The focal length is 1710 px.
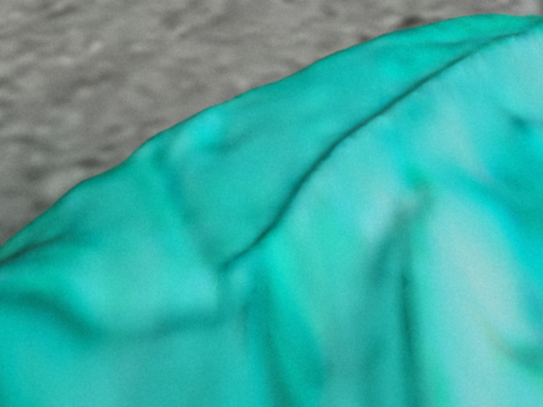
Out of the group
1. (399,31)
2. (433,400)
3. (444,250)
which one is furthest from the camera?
(399,31)

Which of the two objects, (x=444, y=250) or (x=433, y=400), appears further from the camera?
(x=444, y=250)

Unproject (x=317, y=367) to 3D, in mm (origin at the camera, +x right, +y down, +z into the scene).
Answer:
(7, 24, 250)

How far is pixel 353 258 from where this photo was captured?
0.26 meters

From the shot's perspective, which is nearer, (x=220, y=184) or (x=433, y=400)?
(x=433, y=400)

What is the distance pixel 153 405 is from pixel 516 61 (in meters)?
0.10

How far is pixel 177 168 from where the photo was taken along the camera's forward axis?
0.28 m

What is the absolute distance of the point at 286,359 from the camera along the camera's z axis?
0.809 feet

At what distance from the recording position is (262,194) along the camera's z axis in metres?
0.27

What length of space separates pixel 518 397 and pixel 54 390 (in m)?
0.07

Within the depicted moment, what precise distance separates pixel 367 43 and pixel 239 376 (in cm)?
8.2

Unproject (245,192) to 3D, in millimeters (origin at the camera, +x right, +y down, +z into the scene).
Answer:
(-4, -2, 270)

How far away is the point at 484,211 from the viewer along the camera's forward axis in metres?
0.27

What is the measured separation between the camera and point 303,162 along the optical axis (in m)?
0.27

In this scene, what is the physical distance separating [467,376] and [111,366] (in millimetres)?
51

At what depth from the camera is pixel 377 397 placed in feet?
0.79

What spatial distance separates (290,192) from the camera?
10.51 inches

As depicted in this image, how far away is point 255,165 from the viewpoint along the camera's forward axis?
27.4 centimetres

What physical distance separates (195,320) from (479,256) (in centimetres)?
4.5

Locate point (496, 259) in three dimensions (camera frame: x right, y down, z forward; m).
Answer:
(0.035, 0.009, 0.264)

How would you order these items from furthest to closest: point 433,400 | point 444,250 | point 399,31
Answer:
point 399,31
point 444,250
point 433,400

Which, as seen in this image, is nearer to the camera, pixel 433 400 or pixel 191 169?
pixel 433 400
